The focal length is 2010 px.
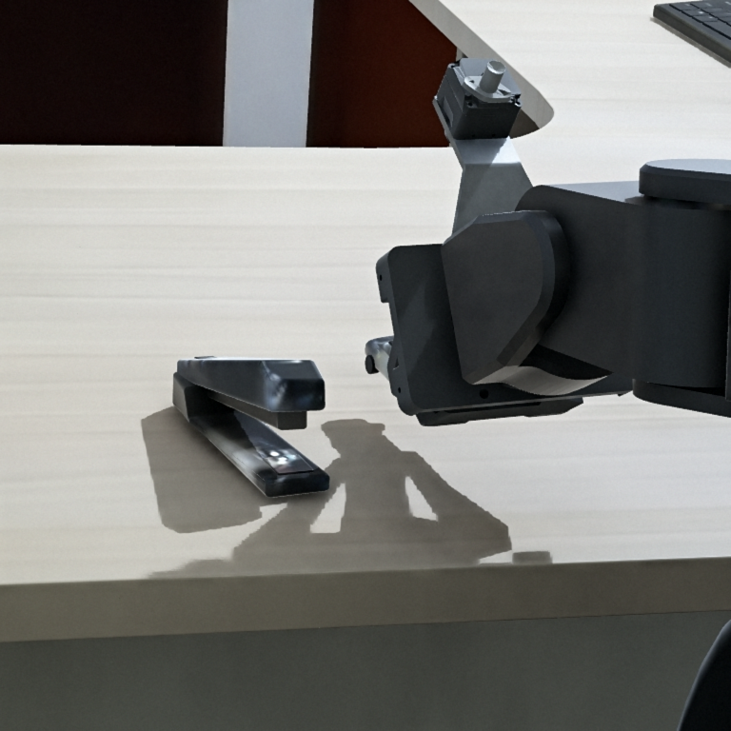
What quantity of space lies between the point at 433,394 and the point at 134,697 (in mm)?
242

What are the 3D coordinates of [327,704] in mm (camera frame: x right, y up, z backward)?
(-18, -158, -939)

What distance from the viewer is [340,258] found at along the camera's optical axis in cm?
111.6

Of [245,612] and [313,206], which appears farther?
[313,206]

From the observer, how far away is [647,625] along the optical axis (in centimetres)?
95.8

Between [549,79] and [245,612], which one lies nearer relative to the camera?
[245,612]

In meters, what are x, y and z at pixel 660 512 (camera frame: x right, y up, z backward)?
(0.122, -0.061, -0.836)

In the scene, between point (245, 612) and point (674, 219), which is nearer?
point (674, 219)

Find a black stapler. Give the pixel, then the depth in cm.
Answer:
[285, 390], 81.2 cm

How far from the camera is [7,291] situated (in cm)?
103.3

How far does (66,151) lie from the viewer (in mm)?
1279

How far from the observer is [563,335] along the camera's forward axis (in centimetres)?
69.7

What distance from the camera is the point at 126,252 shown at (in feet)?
3.617

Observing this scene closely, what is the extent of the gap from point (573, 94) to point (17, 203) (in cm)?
50.1

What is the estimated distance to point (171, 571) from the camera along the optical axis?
0.761 m

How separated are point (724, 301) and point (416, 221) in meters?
0.560

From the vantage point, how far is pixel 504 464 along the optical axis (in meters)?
0.872

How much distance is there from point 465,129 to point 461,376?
10.1 cm
